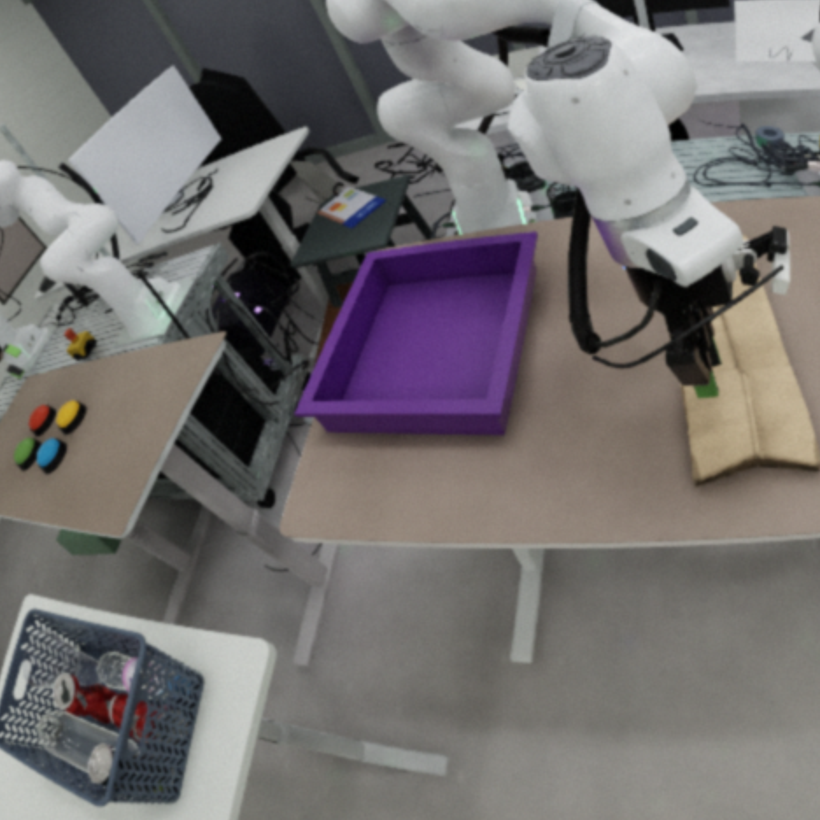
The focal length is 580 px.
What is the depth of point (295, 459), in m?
2.069
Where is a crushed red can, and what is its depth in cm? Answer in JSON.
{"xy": [100, 696], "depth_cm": 66.9}
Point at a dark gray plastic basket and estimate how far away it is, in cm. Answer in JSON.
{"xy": [98, 640], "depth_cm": 70.4}
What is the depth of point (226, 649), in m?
0.698
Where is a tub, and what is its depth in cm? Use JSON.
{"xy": [459, 346], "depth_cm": 85.2}
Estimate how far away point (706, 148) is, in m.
1.151
